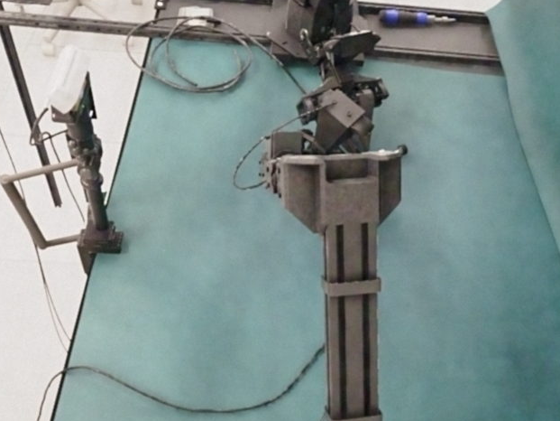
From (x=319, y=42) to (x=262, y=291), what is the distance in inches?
17.91

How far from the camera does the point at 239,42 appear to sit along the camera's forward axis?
3.953 feet

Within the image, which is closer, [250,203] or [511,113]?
[250,203]

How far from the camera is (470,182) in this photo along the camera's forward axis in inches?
39.88

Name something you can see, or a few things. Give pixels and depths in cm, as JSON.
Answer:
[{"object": "screwdriver", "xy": [386, 15], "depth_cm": 128.2}, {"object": "coiled dark grey cable", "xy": [243, 43], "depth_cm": 116.8}]

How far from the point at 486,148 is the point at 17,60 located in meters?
1.08

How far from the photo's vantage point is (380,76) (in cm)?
118.0

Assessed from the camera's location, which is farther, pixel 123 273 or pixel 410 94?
pixel 410 94

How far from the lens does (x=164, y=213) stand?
914mm

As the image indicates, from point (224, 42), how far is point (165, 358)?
0.68 m

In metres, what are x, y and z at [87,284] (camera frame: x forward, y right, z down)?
(0.830, -0.267, 0.102)

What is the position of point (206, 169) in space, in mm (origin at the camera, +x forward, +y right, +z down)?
(981, -119, -67)

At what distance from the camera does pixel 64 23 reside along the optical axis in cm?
117.9

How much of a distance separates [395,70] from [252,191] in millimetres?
435

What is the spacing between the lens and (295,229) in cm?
91.7

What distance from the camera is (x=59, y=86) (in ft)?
2.01

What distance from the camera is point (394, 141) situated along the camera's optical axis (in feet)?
3.49

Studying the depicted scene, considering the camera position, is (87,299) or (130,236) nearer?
(87,299)
